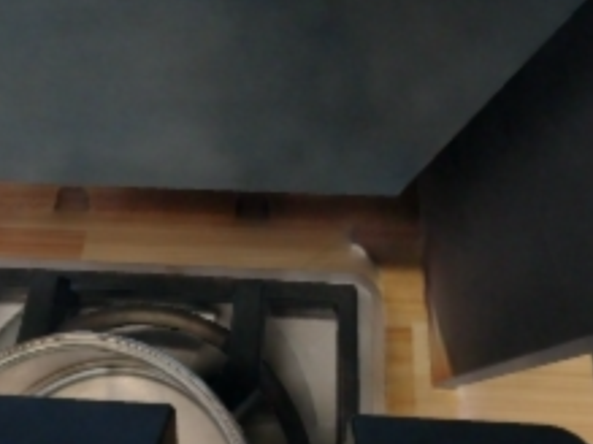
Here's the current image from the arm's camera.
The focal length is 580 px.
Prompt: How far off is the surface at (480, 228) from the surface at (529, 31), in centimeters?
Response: 7.5

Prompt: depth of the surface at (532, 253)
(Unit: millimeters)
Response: 118

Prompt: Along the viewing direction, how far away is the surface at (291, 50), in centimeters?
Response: 8.9

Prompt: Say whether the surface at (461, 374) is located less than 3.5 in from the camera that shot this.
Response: Nope.

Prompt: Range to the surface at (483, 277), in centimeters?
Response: 14.9

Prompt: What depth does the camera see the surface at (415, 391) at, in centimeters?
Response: 20.9

